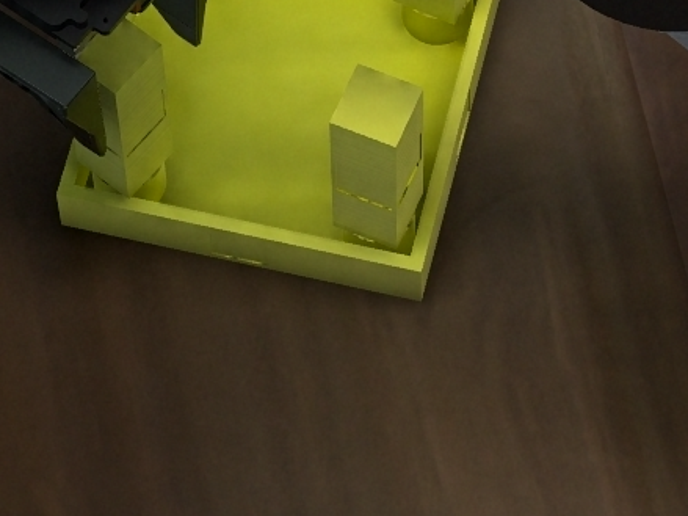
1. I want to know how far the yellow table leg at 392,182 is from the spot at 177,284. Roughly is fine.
approximately 13 cm
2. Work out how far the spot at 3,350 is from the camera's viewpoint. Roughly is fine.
approximately 200 cm
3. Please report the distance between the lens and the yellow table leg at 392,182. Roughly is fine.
approximately 193 cm
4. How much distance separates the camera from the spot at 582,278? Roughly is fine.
approximately 201 cm
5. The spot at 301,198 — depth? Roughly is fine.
approximately 203 cm
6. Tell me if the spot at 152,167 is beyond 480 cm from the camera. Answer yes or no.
no
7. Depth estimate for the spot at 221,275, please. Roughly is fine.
approximately 202 cm
